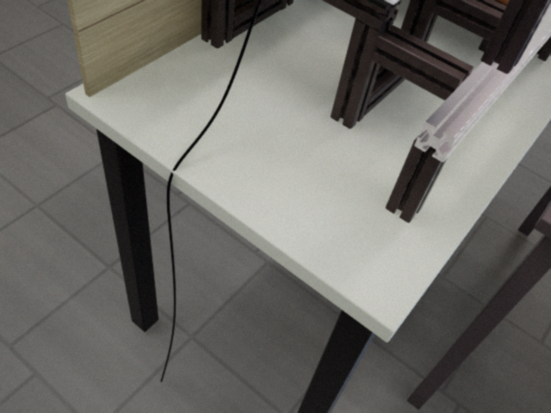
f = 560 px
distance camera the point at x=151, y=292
129cm
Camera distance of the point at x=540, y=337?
151cm
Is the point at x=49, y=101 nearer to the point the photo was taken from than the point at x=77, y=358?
No
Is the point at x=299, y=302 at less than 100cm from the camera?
No
